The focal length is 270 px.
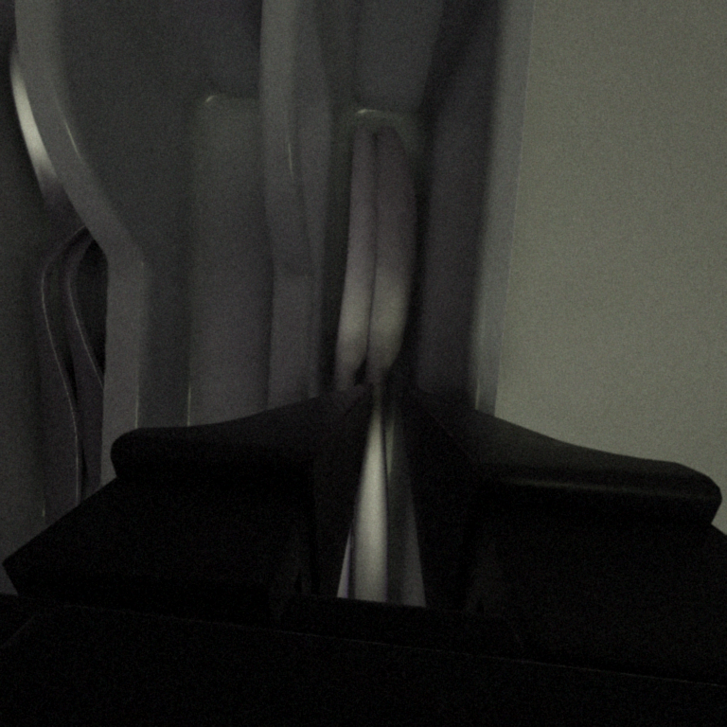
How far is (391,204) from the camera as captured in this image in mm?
122

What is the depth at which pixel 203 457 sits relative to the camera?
1.52 inches

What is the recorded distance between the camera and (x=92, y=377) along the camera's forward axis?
118 millimetres

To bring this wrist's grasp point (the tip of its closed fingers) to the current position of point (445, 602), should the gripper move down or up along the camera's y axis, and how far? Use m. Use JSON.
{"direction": "down", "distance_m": 0.028}

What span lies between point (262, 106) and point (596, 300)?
16.3 cm

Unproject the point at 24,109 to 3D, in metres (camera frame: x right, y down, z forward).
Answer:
(-0.135, -0.101, 0.107)

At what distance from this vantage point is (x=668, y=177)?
13.5 cm

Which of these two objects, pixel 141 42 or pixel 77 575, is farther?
pixel 141 42

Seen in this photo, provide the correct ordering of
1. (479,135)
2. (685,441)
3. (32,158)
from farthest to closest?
(685,441) → (32,158) → (479,135)

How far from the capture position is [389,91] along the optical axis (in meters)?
0.117

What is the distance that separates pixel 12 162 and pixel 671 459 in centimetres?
33.5

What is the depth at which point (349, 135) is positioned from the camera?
0.126 metres

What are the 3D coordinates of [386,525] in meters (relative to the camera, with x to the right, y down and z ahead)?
(0.011, 0.078, 0.130)

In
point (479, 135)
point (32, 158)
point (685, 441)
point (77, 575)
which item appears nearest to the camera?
point (77, 575)

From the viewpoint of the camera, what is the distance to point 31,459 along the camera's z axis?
0.407 ft

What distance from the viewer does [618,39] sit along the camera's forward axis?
5.17 inches

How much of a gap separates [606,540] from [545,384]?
124mm

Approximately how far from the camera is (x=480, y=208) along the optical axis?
7.8cm

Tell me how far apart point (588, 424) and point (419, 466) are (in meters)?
0.120

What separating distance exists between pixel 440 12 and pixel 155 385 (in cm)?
17.3

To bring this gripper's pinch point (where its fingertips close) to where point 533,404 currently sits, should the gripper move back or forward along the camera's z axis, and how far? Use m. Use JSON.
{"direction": "forward", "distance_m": 0.022}

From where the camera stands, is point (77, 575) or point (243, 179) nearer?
point (77, 575)

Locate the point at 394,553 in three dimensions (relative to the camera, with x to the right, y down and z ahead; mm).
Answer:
(15, 94, 133)

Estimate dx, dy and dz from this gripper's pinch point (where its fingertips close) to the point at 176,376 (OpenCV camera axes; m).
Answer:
(-0.095, -0.008, 0.008)

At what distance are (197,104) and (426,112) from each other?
0.103m

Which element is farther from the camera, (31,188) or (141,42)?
(31,188)

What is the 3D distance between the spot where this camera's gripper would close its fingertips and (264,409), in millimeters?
60
